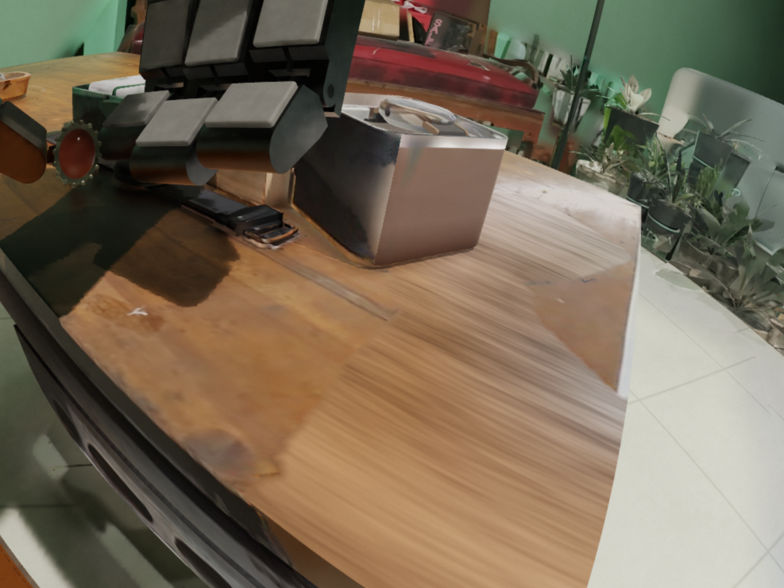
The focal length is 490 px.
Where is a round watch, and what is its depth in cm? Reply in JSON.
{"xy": [400, 110], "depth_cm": 22.7}
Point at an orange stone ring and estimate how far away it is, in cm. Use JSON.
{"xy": [73, 168], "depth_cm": 16.0}
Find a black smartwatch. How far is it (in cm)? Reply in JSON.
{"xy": [262, 214], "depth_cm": 24.4}
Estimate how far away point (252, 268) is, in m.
0.21
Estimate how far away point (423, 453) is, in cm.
14.0
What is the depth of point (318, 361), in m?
0.17
